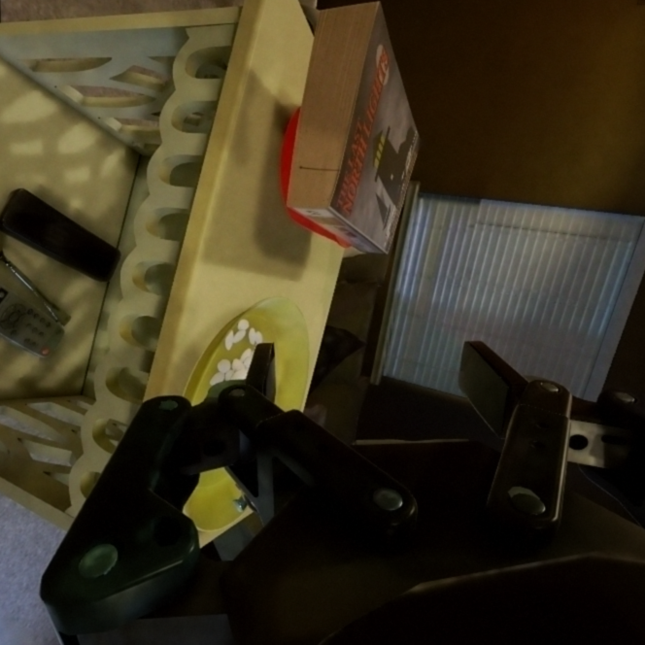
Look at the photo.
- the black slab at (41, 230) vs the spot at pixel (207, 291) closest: the spot at pixel (207, 291)
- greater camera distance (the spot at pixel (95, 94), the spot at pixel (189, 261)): the spot at pixel (95, 94)
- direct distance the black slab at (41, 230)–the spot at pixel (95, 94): 114.7 cm
